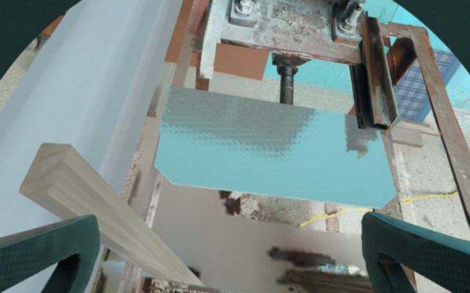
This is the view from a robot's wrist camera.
Measured left/right from the fingertips, the brown wooden stick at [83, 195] sits 0.099 meters to the left.
Measured against the claw, the point at [81, 17] lies left.
Distance from the fingertips to the reflective rectangular sheet @ [251, 151]: 0.366 meters.
Distance from the claw tips to the point at [142, 121] is estimated at 0.344 meters.
To grasp the point at [119, 214], the jaws have to slide left.
To aim directly at the point at [81, 17], the end effector must shift, in its own camera frame, up.
